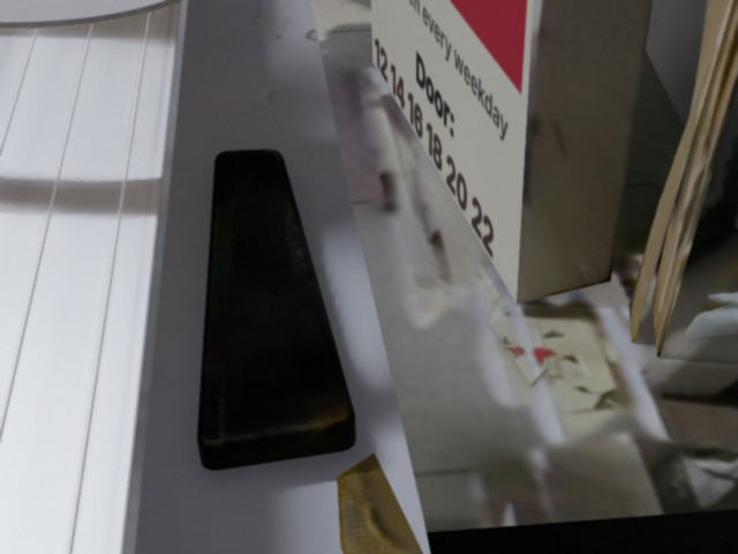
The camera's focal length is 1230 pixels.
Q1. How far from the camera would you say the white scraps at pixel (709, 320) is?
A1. 1.74 m

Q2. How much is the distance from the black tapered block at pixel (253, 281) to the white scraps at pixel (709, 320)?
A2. 1.40 m

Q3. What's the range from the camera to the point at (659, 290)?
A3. 1.75 m

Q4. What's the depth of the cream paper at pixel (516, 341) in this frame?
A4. 1.74 m

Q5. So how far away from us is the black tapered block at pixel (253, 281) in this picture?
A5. 0.45 m

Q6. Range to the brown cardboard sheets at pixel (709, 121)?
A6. 1.53 m

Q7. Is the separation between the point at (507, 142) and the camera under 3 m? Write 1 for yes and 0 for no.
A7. 1

